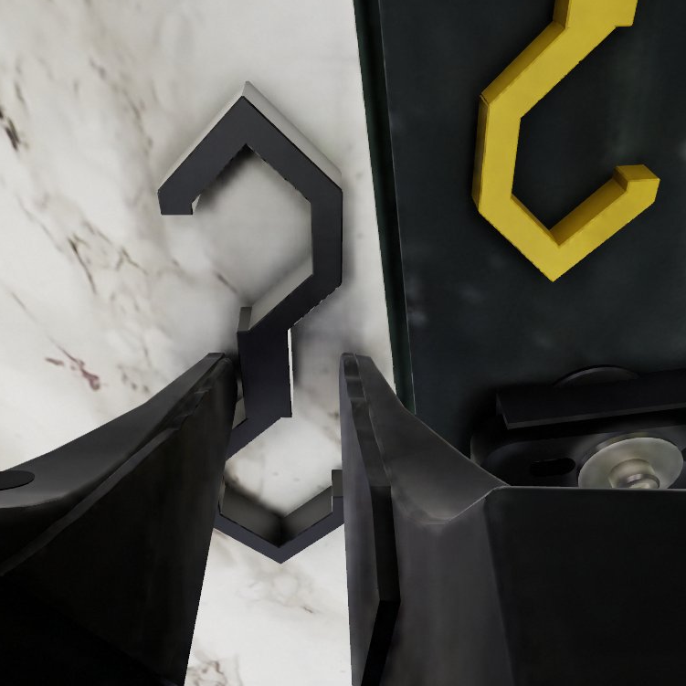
**How much further from the lens than the yellow hook located at [570, 16] is the spot at [576, 446]?
a) 2.8 cm b) 4.7 cm**
b

**What's the depth to the black hook located at [276, 403]?
a) 14.6 cm b) 30.1 cm c) 21.0 cm d) 43.2 cm**
a

**the depth at the spot at [278, 329]?
a) 38.0 cm b) 22.5 cm c) 13.4 cm**
c

**How far away does the spot at [518, 197] sit from the point where this was shot?
a) 1.9 cm b) 3.6 cm c) 6.8 cm d) 12.8 cm**
d

**Can you tell how far the spot at [164, 345] is from the camera?
a) 14.8 cm b) 32.3 cm**
a

